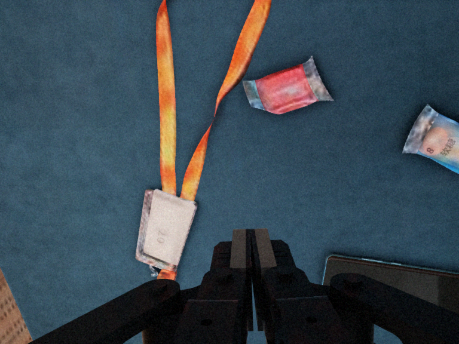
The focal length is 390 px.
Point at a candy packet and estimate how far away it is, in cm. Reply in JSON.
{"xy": [441, 132], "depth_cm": 33.7}
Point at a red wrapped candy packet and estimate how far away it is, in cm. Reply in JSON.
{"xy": [281, 95], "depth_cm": 35.3}
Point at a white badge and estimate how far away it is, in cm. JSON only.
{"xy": [168, 246], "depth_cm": 45.1}
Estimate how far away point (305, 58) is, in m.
0.350
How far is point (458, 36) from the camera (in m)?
0.319
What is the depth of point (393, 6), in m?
0.320
